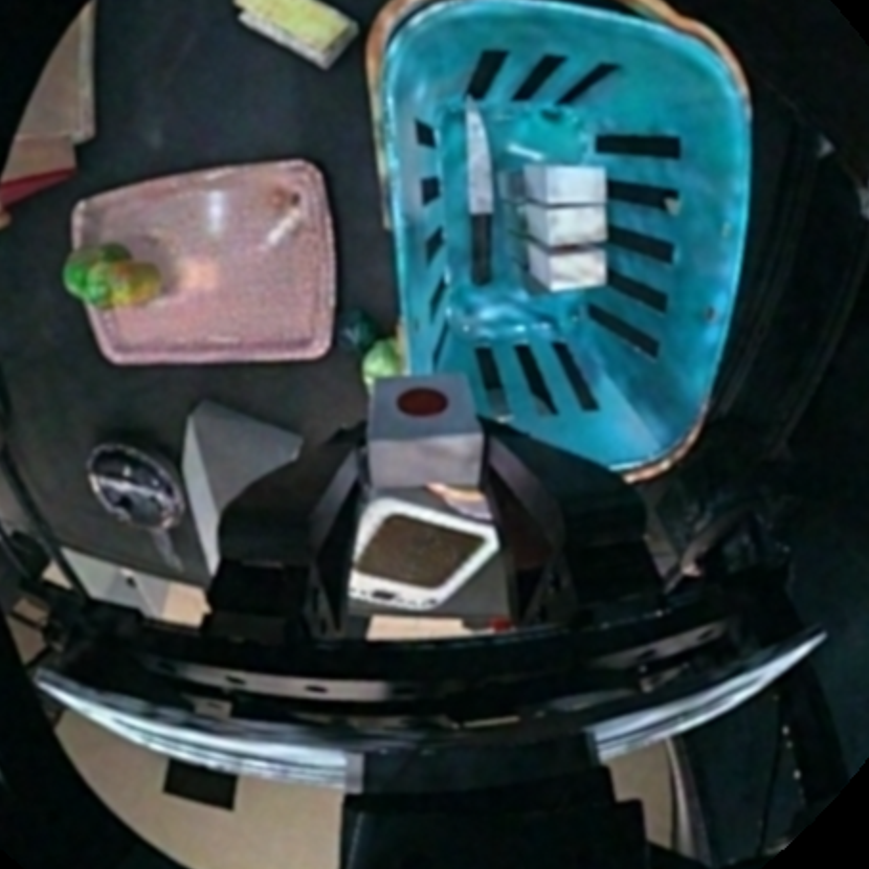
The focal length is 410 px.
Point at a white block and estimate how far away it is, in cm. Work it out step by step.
Position in the image: (431, 448)
Edges: (367, 429), (482, 429)
Apparent size = 482 − 367 = 115 px
Real size ≈ 3.5 cm
Depth = focal length × real size ÷ apparent size = 410 × 3.5 ÷ 115 = 12.5 cm
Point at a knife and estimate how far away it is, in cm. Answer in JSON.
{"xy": [477, 165], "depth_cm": 23.4}
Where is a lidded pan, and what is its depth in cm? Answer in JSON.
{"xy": [138, 477], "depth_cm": 34.4}
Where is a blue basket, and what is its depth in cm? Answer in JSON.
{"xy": [703, 77], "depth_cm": 11.1}
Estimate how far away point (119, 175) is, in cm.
23.5
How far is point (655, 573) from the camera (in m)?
0.062
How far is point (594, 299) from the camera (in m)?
0.276
